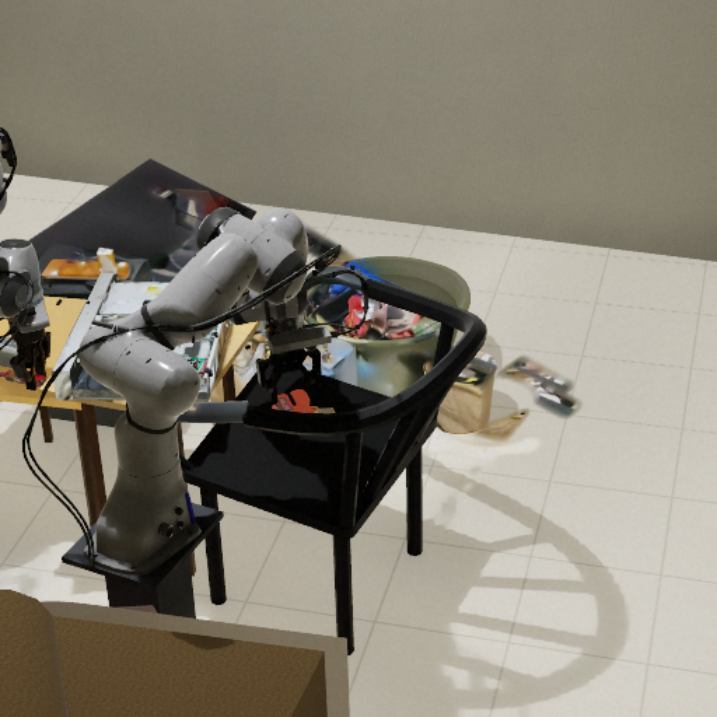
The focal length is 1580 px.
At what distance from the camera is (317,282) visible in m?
3.567

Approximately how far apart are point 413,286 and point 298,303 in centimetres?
104.0

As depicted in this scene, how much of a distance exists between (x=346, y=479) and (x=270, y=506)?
210mm

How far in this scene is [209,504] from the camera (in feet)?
10.923

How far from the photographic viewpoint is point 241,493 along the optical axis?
320.9 cm

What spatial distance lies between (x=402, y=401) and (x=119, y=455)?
54.7cm

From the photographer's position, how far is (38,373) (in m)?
3.524

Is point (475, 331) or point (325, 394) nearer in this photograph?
point (475, 331)

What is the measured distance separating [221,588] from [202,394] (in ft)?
1.547

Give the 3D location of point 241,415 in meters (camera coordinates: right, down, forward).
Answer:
(-0.228, 0.111, 3.081)

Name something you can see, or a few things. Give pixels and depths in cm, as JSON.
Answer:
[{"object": "black chair", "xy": [249, 458], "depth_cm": 330.9}]

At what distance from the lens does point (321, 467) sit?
3278 millimetres

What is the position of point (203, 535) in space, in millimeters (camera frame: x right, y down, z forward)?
(-282, 323, 2878)

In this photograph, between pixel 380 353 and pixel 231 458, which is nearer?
pixel 231 458

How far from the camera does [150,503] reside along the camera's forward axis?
2796 millimetres

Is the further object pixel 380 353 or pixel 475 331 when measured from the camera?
pixel 380 353

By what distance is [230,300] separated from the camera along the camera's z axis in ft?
9.070

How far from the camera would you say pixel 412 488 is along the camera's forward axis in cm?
350.2
